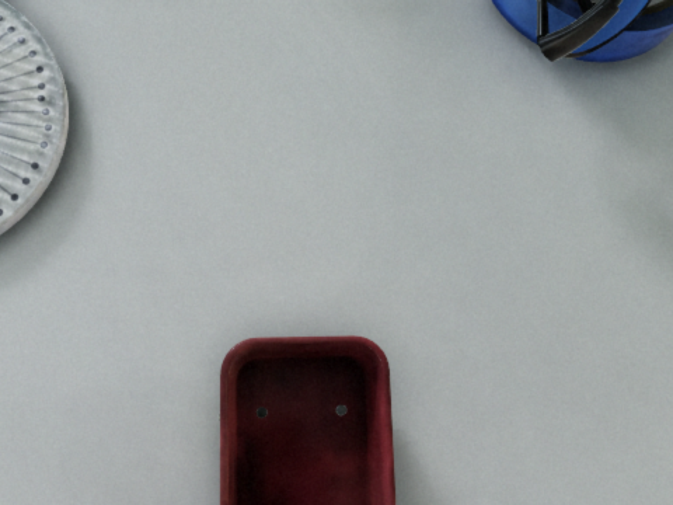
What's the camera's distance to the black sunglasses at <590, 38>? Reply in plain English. Estimated at 10.5 inches.
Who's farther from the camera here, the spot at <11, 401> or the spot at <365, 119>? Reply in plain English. That's the spot at <365, 119>.
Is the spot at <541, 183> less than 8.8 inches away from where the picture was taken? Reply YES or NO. NO
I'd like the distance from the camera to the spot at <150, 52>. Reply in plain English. Approximately 11.1 inches.
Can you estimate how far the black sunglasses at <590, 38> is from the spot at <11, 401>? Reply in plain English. Approximately 9.1 inches.
